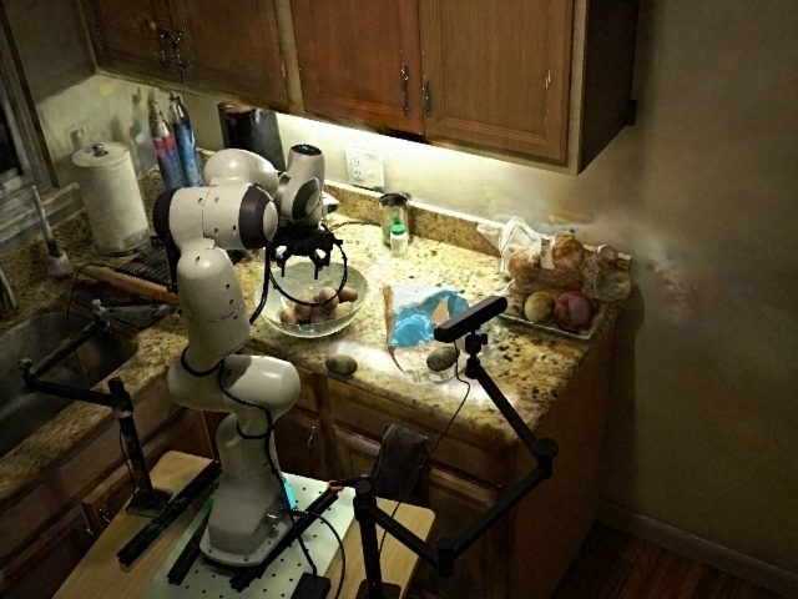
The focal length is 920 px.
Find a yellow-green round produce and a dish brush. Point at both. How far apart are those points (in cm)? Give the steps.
Yellow-green round produce: at (540, 301), depth: about 229.3 cm
Dish brush: at (59, 270), depth: about 266.6 cm
Difference across the image: about 133.9 cm
Depth difference = 266.6 - 229.3 = 37.3 cm
Straight-line distance = sqrt(difference across the image^2 + depth difference^2) = sqrt(133.9^2 + 37.3^2) = 139.0 cm
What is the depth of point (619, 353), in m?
2.592
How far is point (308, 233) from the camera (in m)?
2.053
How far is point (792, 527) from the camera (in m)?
2.582
